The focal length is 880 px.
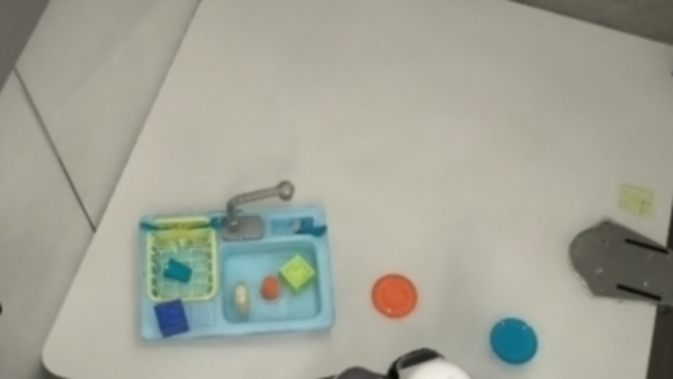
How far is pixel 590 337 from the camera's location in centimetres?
187.9

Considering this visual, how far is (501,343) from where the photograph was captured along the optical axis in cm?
181.5

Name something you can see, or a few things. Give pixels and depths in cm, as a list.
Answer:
- yellow dish rack (210, 248): 179.5 cm
- blue dish (507, 346): 181.3 cm
- orange plate (399, 303): 187.1 cm
- light green block (296, 282): 179.1 cm
- grey toy faucet (250, 224): 181.2 cm

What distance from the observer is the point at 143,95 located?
195.5 centimetres

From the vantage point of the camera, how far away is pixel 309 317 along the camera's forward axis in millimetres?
1814

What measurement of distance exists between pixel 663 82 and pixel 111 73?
1305mm

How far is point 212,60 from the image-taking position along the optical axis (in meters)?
2.099

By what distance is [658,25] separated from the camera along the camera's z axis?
7.066ft

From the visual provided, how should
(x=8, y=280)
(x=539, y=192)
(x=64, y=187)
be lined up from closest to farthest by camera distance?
(x=8, y=280), (x=64, y=187), (x=539, y=192)

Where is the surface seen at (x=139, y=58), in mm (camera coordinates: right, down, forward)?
(-417, -277, 1848)

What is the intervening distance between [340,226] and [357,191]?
0.094m

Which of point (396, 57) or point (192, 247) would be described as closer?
point (192, 247)

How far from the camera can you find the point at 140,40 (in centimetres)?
182.2

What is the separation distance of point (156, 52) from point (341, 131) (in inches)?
18.03

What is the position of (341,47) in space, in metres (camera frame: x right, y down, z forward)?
(0.012, -0.343, 2.138)

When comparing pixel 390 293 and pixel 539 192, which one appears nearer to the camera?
pixel 390 293

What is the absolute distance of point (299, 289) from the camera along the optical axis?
1.822 m

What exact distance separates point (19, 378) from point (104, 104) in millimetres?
567
